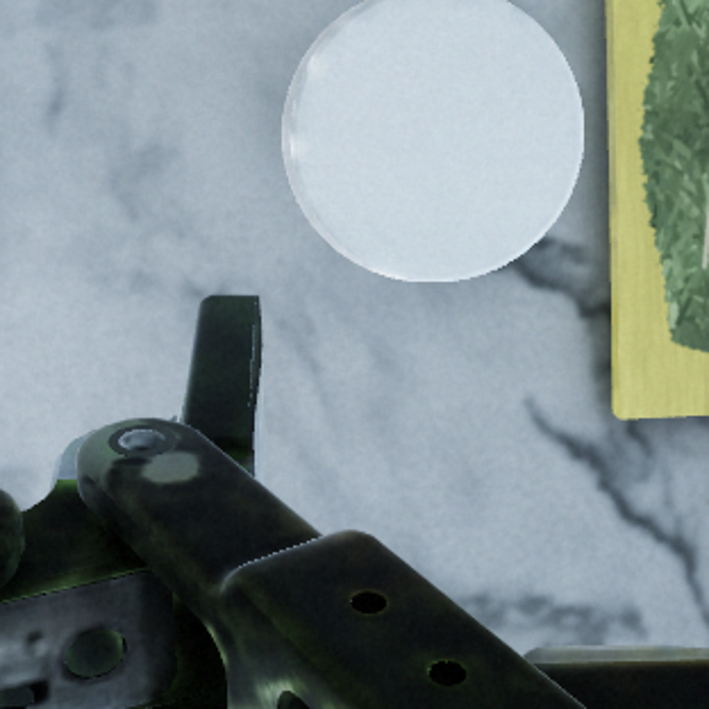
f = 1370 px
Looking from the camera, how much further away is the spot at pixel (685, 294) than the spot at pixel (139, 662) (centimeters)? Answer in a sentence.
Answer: How much farther the spot at pixel (685, 294) is than the spot at pixel (139, 662) from the camera: 19.3 centimetres.
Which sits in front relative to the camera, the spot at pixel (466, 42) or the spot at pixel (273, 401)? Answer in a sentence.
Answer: Of the spot at pixel (466, 42) and the spot at pixel (273, 401), nearest the camera position is the spot at pixel (466, 42).
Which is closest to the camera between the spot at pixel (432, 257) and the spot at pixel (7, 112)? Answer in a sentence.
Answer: Comparing the spot at pixel (432, 257) with the spot at pixel (7, 112), the nearer to the camera is the spot at pixel (432, 257).
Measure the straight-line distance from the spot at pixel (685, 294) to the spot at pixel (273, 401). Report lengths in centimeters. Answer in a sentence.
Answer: Going straight from the spot at pixel (685, 294) to the spot at pixel (273, 401) covers 9.8 centimetres.
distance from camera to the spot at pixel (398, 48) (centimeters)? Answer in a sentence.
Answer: From the viewpoint of this photo, the spot at pixel (398, 48) is 21.6 centimetres away.
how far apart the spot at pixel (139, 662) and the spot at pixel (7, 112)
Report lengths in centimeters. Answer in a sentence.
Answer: A straight line from the spot at pixel (139, 662) to the spot at pixel (7, 112) would be 21.8 centimetres long.
